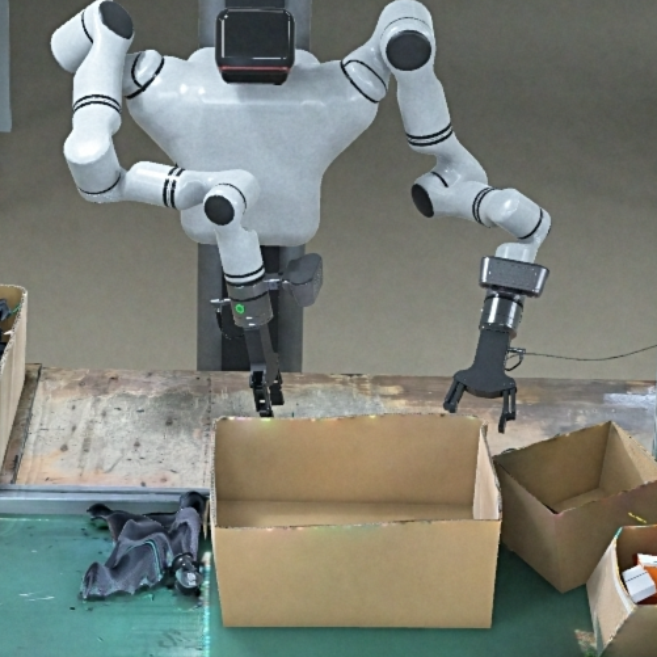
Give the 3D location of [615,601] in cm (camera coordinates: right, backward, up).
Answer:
(37.3, -401.9, -35.5)

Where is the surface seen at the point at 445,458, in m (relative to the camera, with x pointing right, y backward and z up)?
(0.163, -4.326, -0.181)

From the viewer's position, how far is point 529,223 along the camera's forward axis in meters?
4.512

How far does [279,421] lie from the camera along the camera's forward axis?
14.064ft

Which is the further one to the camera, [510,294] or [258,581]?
[510,294]

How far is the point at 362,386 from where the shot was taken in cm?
471.2

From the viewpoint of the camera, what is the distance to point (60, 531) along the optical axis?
14.204 feet

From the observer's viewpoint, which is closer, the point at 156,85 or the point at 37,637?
the point at 37,637

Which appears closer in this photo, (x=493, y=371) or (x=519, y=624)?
(x=519, y=624)

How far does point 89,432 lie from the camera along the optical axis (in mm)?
4566

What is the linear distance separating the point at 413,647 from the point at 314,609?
142mm

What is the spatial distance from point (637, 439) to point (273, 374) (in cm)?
55.9

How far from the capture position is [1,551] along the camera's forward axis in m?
4.279

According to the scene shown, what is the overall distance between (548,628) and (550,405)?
605 mm

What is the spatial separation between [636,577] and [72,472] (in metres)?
0.893

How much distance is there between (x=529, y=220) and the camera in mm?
4511

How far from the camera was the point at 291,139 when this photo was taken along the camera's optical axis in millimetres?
4579

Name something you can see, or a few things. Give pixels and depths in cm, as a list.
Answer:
- empty cardboard box [298, 543]: 404.3 cm
- dark grey cloth [140, 534]: 426.3 cm
